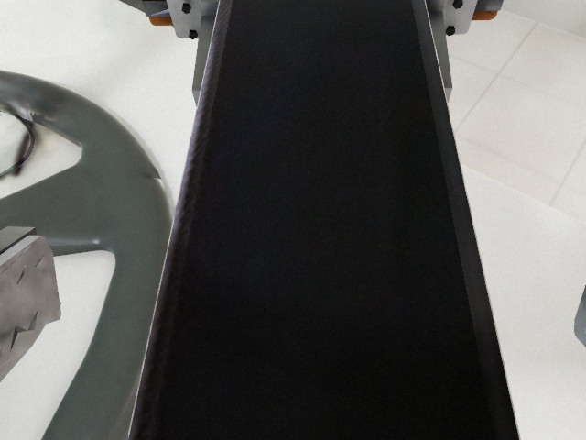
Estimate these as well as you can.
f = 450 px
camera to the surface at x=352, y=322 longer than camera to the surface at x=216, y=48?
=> no
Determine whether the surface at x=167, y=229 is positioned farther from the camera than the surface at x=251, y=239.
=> yes
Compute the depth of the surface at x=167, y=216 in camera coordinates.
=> 364 millimetres or so.
